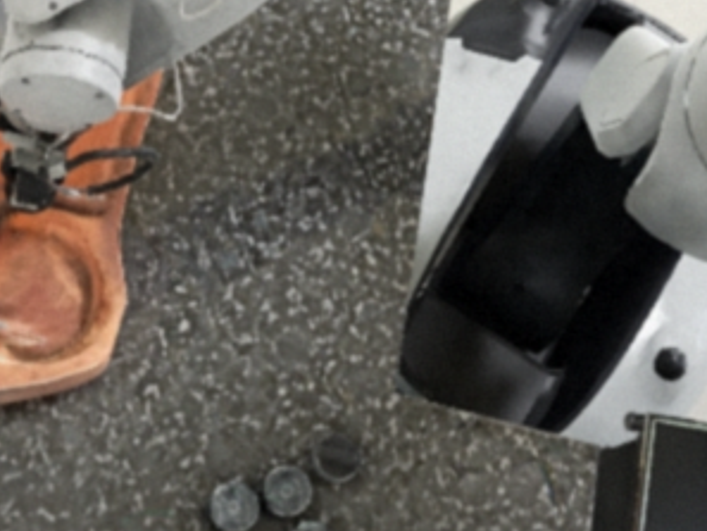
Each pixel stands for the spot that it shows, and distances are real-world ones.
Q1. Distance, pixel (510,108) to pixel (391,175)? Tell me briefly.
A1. ~0.71 m

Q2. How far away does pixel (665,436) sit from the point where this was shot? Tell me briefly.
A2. Pixel (665,436) sits about 1.27 m away.

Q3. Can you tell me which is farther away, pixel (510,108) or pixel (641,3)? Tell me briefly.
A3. Pixel (641,3).

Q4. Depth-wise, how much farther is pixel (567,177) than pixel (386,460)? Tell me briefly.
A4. It's 0.75 m farther away.

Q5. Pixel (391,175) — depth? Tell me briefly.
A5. It's 1.24 m away.

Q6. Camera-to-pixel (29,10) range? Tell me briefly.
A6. Somewhere near 0.77 m.

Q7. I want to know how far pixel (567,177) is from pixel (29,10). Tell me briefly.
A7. Around 1.24 m.

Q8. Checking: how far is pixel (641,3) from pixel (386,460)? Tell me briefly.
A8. About 1.58 m apart.

